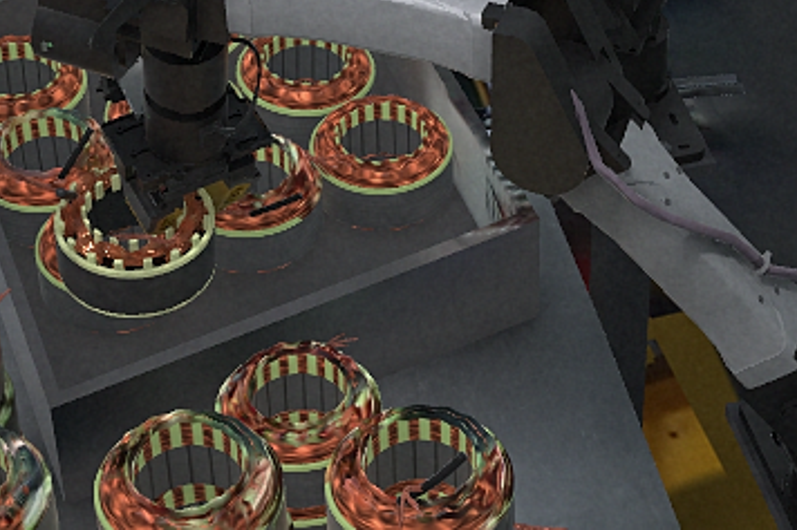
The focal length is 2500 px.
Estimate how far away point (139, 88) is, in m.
1.734
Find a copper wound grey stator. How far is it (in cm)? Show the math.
Position in the image: (88, 273)
Endpoints: (106, 167), (106, 314)
Apparent size = 314 - 167 = 147 px
Physical size ≈ 10.8 cm
Distance = focal length * physical size / apparent size = 2500 * 10.8 / 147 = 183.7 cm
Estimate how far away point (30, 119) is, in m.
1.969
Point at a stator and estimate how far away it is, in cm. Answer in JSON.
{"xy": [381, 126], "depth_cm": 200.0}
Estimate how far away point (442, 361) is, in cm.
187.2
